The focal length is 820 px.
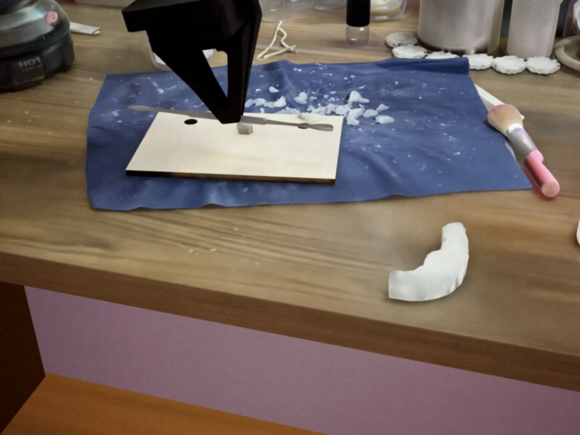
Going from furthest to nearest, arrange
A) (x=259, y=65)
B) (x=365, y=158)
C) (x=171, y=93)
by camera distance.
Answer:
(x=259, y=65)
(x=171, y=93)
(x=365, y=158)

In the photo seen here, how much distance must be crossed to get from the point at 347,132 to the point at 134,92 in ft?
0.650

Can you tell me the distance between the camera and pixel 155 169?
0.583 metres

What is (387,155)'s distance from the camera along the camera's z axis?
0.608 meters

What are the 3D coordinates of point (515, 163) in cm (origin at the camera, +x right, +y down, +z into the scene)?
(16.5, -3.9, 59.5)

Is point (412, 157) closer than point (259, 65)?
Yes

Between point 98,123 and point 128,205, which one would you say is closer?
point 128,205

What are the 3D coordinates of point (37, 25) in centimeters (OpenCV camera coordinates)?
(-22.2, -16.9, 71.9)

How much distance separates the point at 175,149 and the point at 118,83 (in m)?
0.153

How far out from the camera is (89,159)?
1.999ft

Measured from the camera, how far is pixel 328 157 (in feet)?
1.951

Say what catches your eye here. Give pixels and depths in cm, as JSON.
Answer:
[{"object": "white scalloped disc", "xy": [484, 59], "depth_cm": 75.4}, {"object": "white flat bar", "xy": [489, 104], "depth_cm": 68.0}, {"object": "white curved strip", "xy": [414, 283], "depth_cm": 45.9}, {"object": "makeup brush", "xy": [534, 166], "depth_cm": 57.3}]

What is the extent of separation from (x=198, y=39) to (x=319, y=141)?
0.130 meters

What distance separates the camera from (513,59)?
75.0 centimetres

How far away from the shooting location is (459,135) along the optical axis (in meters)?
0.633

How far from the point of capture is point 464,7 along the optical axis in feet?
2.429

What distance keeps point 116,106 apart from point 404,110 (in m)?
0.241

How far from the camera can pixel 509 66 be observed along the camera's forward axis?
0.737 metres
